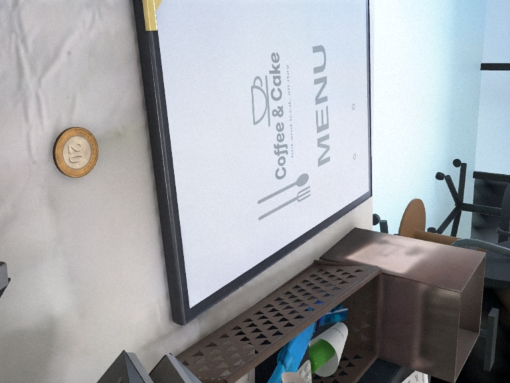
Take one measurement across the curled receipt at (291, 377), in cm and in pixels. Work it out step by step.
Real size: about 1.5 cm
Opposite edges: (281, 377), (301, 377)
Size in pixels = 301 - 281 = 20 px
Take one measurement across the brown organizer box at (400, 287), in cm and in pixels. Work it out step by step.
Real size: about 13.4 cm
Opposite edges: (386, 361), (410, 238)
Size in pixels = sqrt((410 - 386)^2 + (361 - 238)^2) = 125 px
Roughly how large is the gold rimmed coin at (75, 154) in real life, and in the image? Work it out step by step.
Real size: about 2.9 cm
Opposite edges: (75, 127), (75, 177)
Size in pixels = 177 - 127 = 50 px
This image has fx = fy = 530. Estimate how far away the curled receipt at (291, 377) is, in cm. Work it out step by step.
Depth = focal length * real size / size in pixels = 530 * 1.5 / 20 = 39.8 cm
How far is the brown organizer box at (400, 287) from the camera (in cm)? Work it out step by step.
Depth = focal length * real size / size in pixels = 530 * 13.4 / 125 = 56.8 cm
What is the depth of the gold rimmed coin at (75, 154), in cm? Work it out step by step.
Depth = focal length * real size / size in pixels = 530 * 2.9 / 50 = 30.7 cm
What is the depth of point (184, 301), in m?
0.40
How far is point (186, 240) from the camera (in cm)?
38.5
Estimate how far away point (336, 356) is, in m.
0.53
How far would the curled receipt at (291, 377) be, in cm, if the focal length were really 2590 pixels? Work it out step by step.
Depth = focal length * real size / size in pixels = 2590 * 1.5 / 20 = 194.2 cm
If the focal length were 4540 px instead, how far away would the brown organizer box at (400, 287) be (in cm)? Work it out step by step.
Depth = focal length * real size / size in pixels = 4540 * 13.4 / 125 = 486.7 cm
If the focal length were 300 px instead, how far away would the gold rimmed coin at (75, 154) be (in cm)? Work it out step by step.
Depth = focal length * real size / size in pixels = 300 * 2.9 / 50 = 17.4 cm
